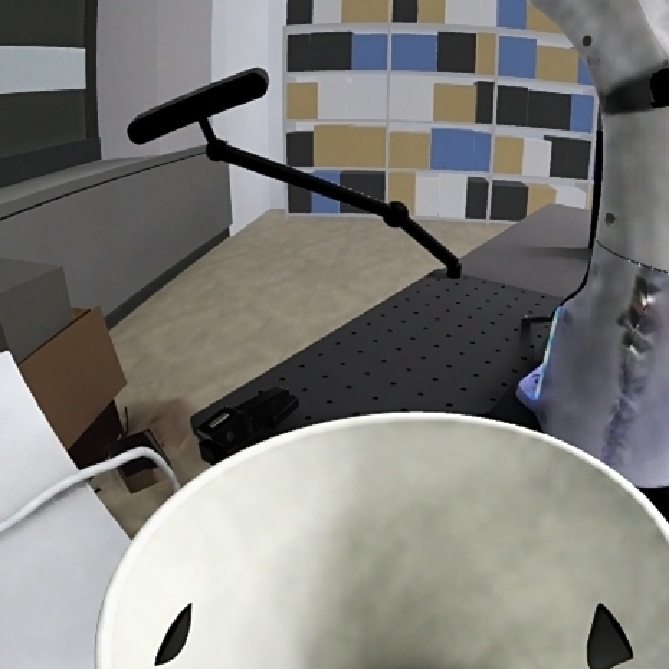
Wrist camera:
Query: Depth reading at the paper cup at <376, 544>?
A: 7.1 centimeters B: 17.7 centimeters C: 11.2 centimeters
Result: C: 11.2 centimeters
Query: Distance from camera: which is greater, the spot at <422, 612> or the spot at <623, 489>?
A: the spot at <623, 489> B: the spot at <422, 612>
Result: B: the spot at <422, 612>
Query: I need to know if the spot at <258, 642> is closer than 5 centimeters to the camera.
A: No B: Yes
Result: A: No
Query: i need the depth for the spot at <527, 333>
A: 52.1 centimeters B: 24.1 centimeters
Result: A: 52.1 centimeters
Query: I wonder if the spot at <567, 668> is further away from the camera than the spot at <476, 308>.
A: Yes B: No
Result: B: No
